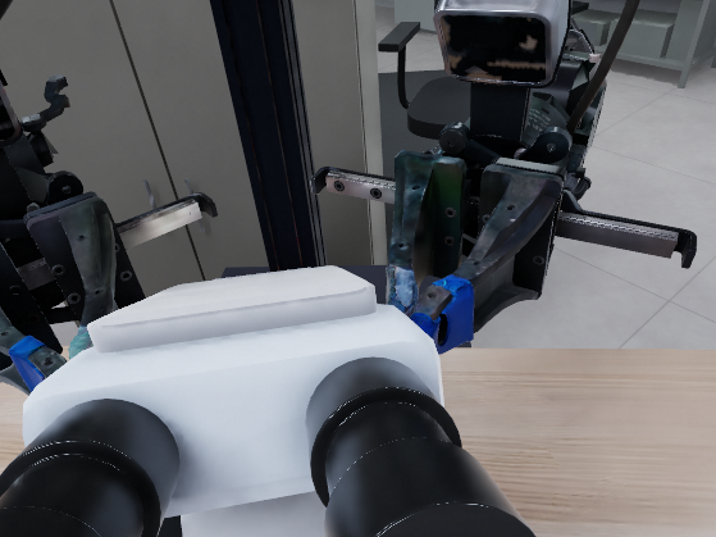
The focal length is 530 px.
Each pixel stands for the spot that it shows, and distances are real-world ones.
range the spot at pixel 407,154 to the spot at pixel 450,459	6.4 inches.
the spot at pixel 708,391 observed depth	21.5 inches.
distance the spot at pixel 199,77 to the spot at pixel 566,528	38.9 inches.
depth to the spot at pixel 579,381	22.3 inches.
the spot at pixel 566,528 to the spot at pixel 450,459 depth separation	14.5 inches.
